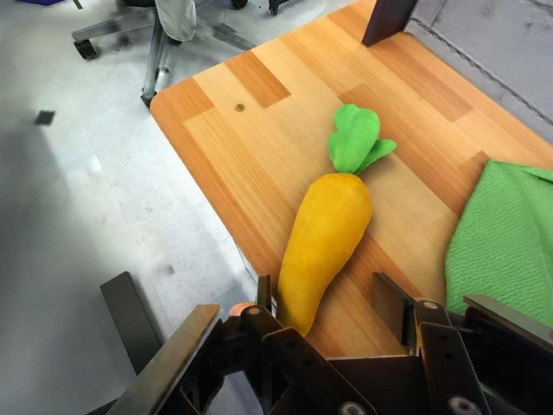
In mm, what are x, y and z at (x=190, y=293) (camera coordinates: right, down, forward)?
(-224, 225, 710)

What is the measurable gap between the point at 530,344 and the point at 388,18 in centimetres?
25.8

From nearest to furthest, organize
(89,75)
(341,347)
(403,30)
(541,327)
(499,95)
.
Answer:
(541,327) < (341,347) < (499,95) < (403,30) < (89,75)

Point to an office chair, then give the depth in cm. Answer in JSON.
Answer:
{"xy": [153, 65], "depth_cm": 88.2}

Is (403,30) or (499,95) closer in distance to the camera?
(499,95)

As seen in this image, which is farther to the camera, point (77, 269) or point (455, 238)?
point (77, 269)

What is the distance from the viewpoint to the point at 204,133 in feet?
0.699

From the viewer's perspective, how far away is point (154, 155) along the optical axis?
870mm

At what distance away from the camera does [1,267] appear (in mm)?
724

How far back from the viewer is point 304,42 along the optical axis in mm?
256

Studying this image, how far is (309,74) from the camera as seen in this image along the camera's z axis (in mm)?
240

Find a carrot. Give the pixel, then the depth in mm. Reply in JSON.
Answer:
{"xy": [329, 247], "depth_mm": 148}

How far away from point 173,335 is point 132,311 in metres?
0.684

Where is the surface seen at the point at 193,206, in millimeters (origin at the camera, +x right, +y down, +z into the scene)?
(-248, -4, 806)

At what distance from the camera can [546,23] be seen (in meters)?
0.185

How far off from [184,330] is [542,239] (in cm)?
22.3

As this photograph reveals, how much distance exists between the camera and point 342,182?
0.518 ft

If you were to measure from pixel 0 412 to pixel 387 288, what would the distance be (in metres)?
0.915

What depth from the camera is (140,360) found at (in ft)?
2.034
